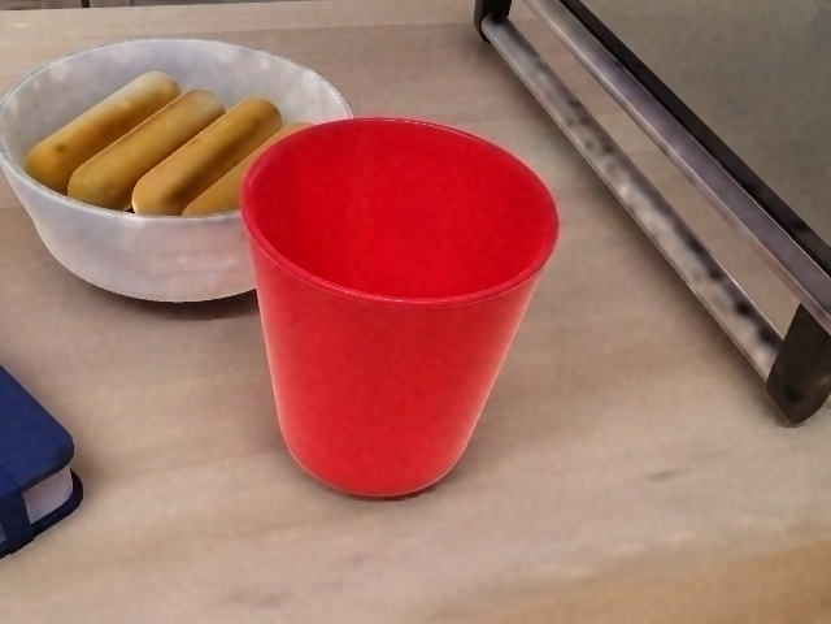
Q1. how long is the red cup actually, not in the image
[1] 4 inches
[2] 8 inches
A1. [1] 4 inches

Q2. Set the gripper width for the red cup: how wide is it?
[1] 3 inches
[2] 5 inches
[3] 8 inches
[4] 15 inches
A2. [1] 3 inches

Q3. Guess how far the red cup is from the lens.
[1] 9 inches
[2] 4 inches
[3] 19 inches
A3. [1] 9 inches

